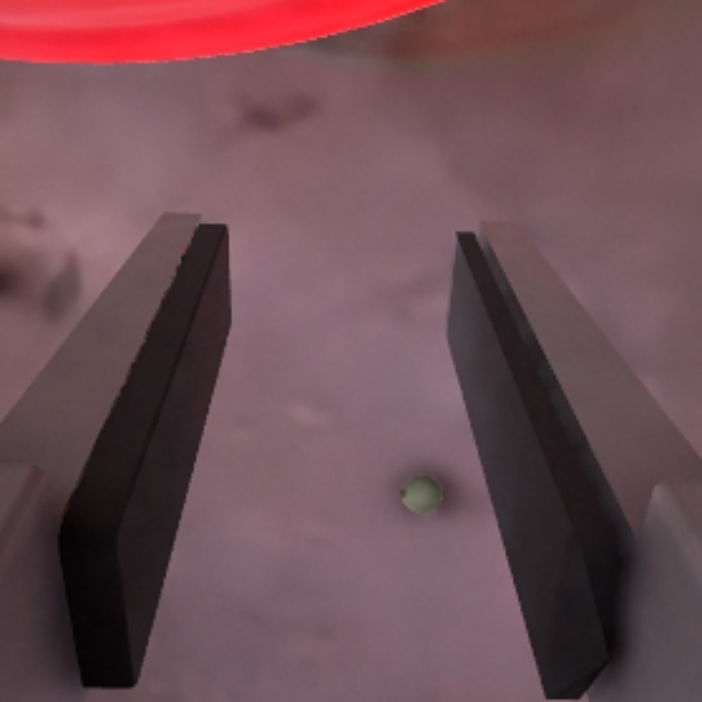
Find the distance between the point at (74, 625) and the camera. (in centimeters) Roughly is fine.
The camera is 4 centimeters from the point at (74, 625).
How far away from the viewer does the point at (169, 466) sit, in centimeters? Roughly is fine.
It's roughly 5 centimeters from the lens.
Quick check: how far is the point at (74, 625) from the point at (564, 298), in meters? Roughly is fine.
Roughly 0.04 meters.
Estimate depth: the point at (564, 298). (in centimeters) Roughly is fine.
Roughly 6 centimeters from the viewpoint.
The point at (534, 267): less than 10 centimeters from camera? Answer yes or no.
yes
